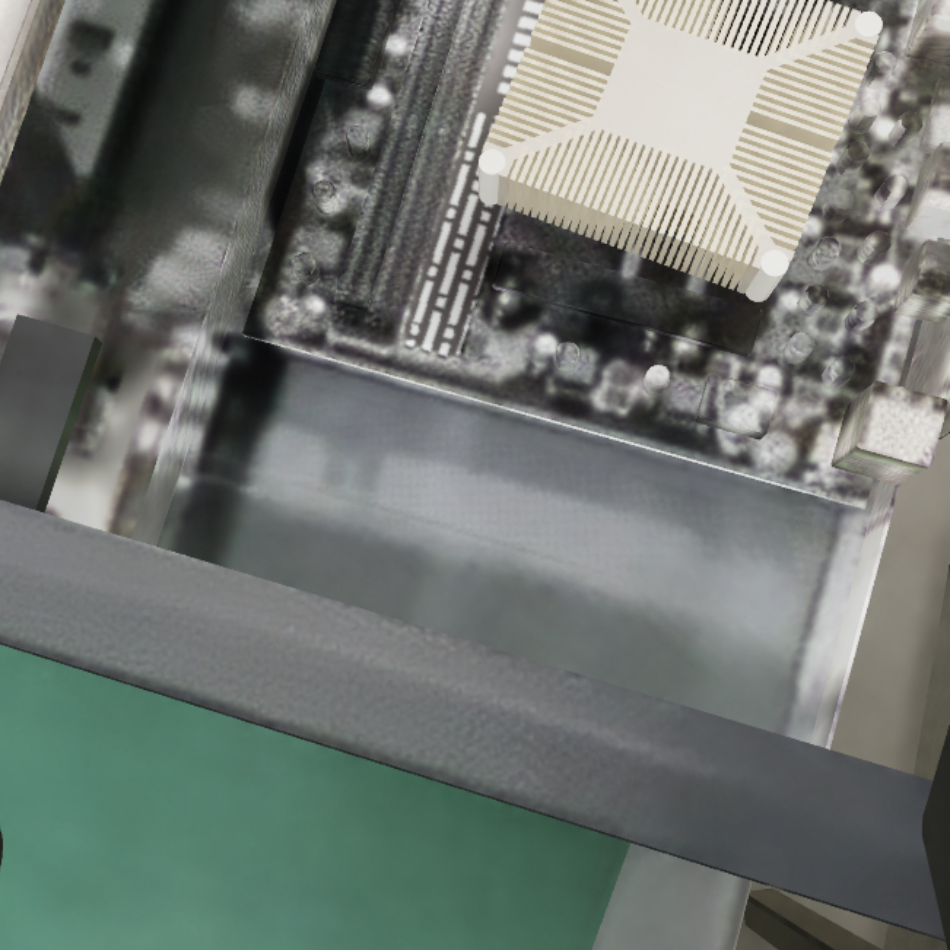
<question>Would you need to slide right to line up with the finned heatsink seen at <620, 145>?</question>
<answer>Yes</answer>
<question>how far sideways is point <480, 47> from the tool tip
Reply in plain English.</question>
<answer>0.7 cm to the right, approximately.</answer>
<question>Tell me the sideways offset of point <944, 340> relative to the end effector. Reply in plain English.</question>
<answer>Just about 12.7 cm to the right.</answer>
<question>Right or left: which way to slide the gripper toward point <864, 44>? Reply in plain English.</question>
<answer>Easy: right.</answer>
<question>Depth reading at the finned heatsink seen at <620, 145>? Reply in plain English.</question>
<answer>Roughly 29.2 cm.</answer>
<question>what's the forward distance to point <864, 44> from the fingertips along the approach axis
Reply in plain English.</question>
<answer>Approx. 23.2 cm.</answer>
